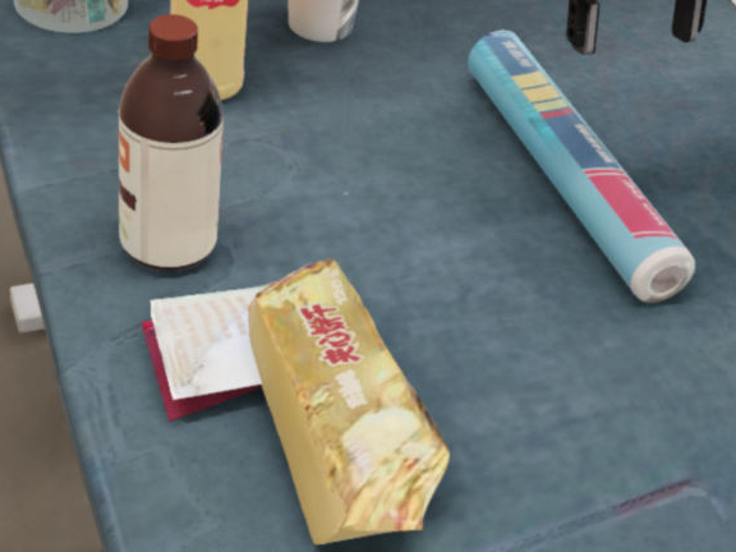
Operator: i need the depth for the light blue tube near (589, 161)
In centimeters, please. Roughly is fine.
Robot: 106 centimeters
Operator: Give me the range from the camera to the gold biscuit packet near (320, 344). In centimeters, please. Roughly is fine.
Robot: 87 centimeters
Operator: I'm checking: the dark brown bottle near (185, 233) further than 200 centimeters from the camera? Yes or no?
Robot: no
Operator: Can you tell how far the spot at (0, 551) is from the camera? In centimeters, please. Roughly is fine.
Robot: 168 centimeters
Operator: Could you check if the white flat packet near (185, 367) is closer to the camera than 150 centimeters? Yes or no?
Robot: yes
Operator: What's the depth to the spot at (582, 165)? In centimeters, please. Roughly is fine.
Robot: 106 centimeters
Operator: Estimate the real-world distance between the light blue tube near (589, 161) and the dark brown bottle near (185, 233). In centimeters, please. Roughly is fine.
Robot: 31 centimeters
